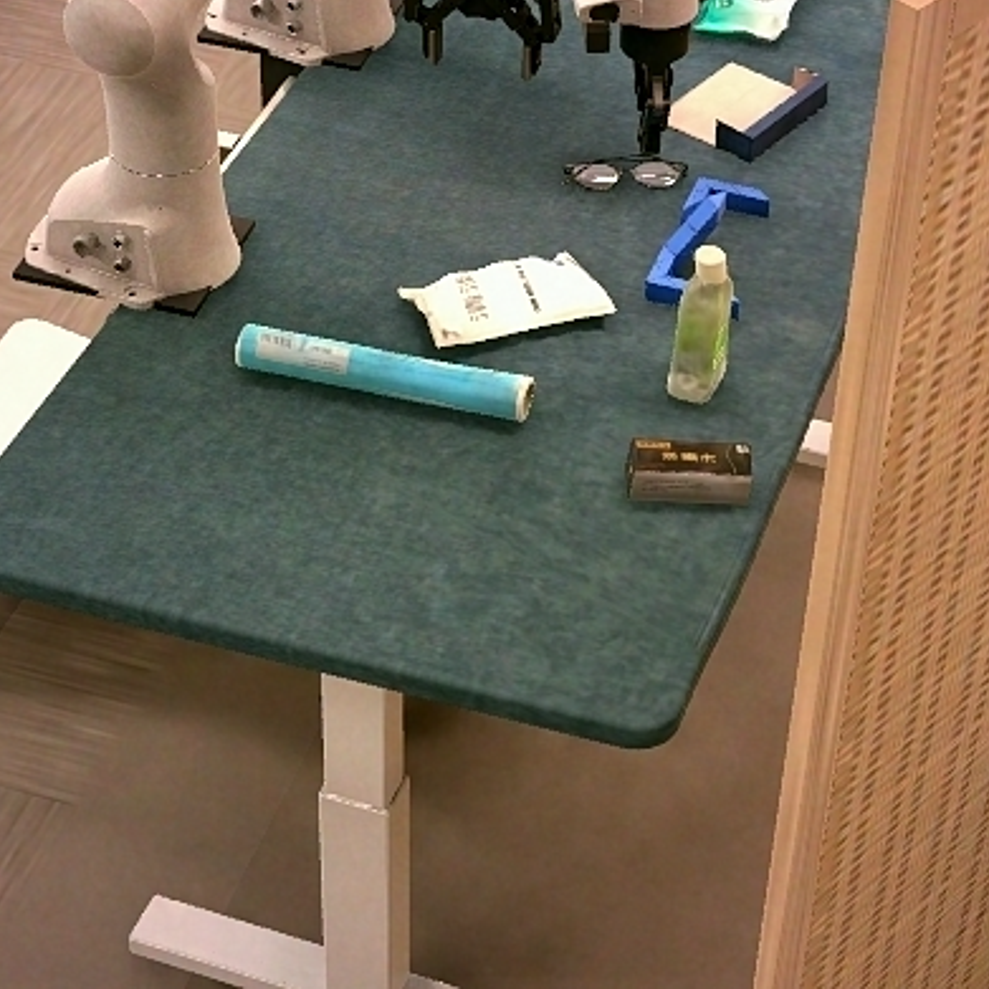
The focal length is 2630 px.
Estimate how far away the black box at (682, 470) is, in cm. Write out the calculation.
Actual span ≈ 12.0 cm
Opposite edges: (625, 468), (750, 474)
Span in pixels = √((750 - 625)² + (474 - 468)²) = 125 px
Depth = focal length × actual span / span in pixels = 2630 × 12.0 / 125 = 252.5 cm
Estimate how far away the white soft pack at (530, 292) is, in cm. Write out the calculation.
Actual span ≈ 18.4 cm
Opposite edges: (425, 315), (591, 279)
Span in pixels = √((591 - 425)² + (315 - 279)²) = 170 px
Depth = focal length × actual span / span in pixels = 2630 × 18.4 / 170 = 284.7 cm
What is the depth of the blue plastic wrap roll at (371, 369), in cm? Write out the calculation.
Actual span ≈ 30.3 cm
Opposite edges: (235, 344), (531, 400)
Span in pixels = √((531 - 235)² + (400 - 344)²) = 301 px
Depth = focal length × actual span / span in pixels = 2630 × 30.3 / 301 = 264.7 cm
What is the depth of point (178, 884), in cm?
309.1
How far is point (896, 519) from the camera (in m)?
1.60
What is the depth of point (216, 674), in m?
3.35
